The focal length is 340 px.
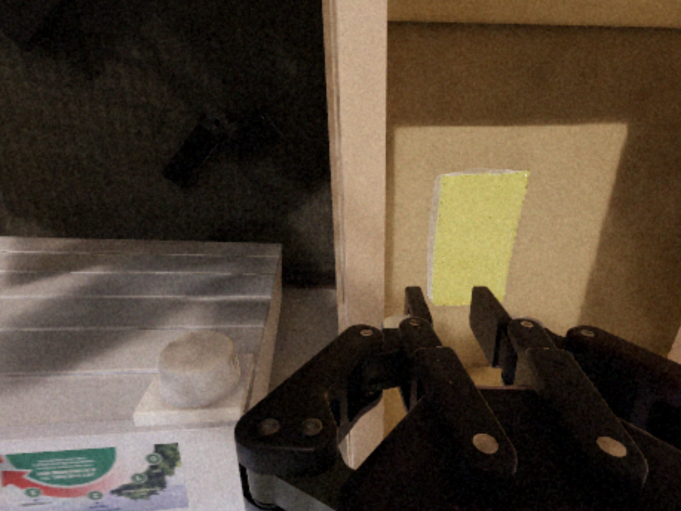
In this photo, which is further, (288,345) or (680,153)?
(288,345)

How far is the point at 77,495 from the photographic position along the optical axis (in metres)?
0.291

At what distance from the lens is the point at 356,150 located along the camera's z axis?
0.500 ft

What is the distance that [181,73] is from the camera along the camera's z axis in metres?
0.732

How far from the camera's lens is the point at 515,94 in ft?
0.854

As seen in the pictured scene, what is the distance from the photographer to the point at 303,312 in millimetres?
686

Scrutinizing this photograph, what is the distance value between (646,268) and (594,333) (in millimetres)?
315

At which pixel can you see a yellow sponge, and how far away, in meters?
(485, 244), 0.281 meters

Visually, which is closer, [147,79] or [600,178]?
[600,178]

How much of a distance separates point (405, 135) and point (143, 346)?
0.334 meters

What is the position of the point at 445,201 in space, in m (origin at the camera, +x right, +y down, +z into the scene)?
(0.085, -0.042, 0.264)

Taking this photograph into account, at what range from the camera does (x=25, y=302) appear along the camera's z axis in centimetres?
44.7

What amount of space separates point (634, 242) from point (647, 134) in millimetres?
102

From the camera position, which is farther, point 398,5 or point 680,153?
point 680,153

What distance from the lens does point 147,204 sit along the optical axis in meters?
0.821

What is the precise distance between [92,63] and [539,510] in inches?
36.71

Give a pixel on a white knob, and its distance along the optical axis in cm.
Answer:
(204, 363), 28.2 cm

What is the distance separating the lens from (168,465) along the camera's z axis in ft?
0.943

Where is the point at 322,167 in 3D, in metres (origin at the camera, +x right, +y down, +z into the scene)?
(-0.034, -0.206, 0.815)
